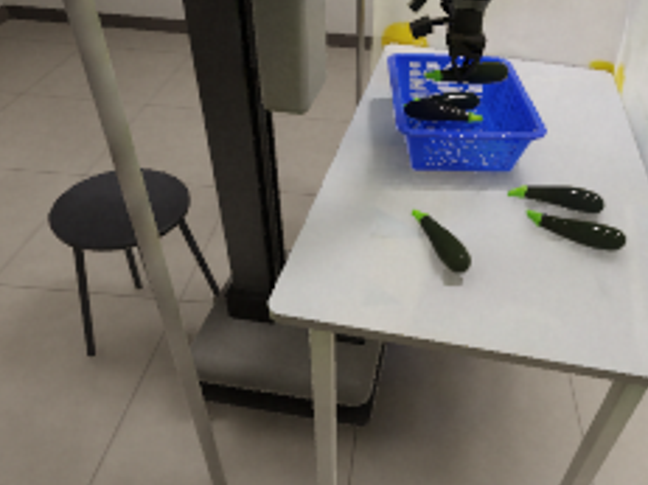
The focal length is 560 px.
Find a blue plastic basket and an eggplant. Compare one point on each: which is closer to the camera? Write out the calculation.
Blue plastic basket: pixel (503, 110), depth ≈ 120.9 cm
Eggplant: pixel (582, 197), depth ≈ 99.8 cm
Depths: 99.8 < 120.9
Closer: eggplant
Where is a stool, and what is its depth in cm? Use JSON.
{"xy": [102, 222], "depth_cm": 131.4}
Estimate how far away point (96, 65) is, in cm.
46.5
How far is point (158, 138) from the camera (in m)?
2.469
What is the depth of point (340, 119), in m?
2.715
